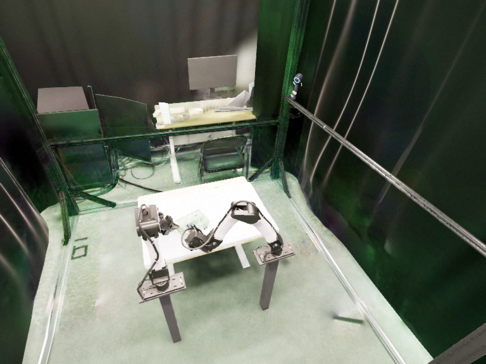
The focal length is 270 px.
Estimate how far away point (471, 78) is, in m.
1.21
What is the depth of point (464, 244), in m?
1.33
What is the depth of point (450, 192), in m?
1.37
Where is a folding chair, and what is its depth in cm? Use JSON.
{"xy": [210, 151], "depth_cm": 268.4}
